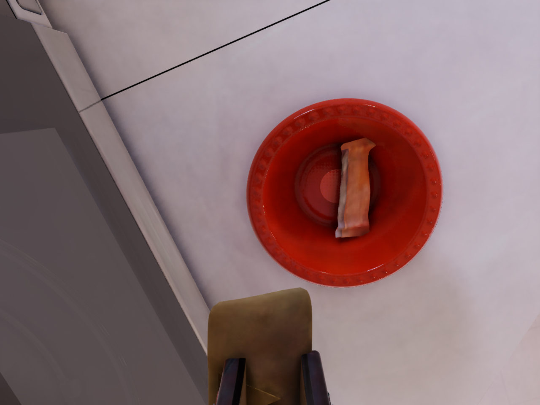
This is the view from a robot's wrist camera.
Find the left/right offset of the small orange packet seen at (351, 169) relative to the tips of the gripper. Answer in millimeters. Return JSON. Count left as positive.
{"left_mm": -67}
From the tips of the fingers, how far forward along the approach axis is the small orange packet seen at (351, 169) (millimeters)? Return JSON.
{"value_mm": 219}
